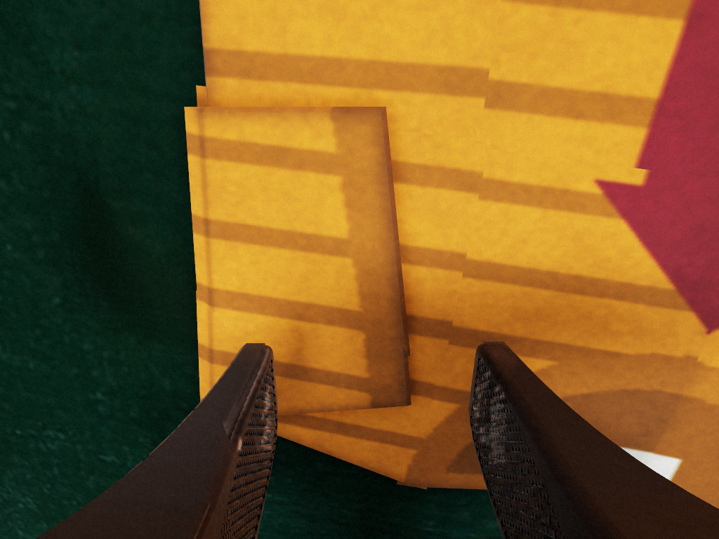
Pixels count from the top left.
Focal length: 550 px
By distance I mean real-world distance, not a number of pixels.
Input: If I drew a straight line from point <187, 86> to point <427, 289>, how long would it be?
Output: 0.097 m
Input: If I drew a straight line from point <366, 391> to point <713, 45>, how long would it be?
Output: 0.143 m
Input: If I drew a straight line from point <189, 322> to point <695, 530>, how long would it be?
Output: 0.174 m
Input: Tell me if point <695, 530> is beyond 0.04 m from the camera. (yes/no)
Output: yes
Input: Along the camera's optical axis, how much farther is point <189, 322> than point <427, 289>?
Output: 0.027 m
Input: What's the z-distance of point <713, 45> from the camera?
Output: 0.135 m
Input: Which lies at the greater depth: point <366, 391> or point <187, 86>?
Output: point <366, 391>
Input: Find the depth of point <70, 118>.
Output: 0.174 m
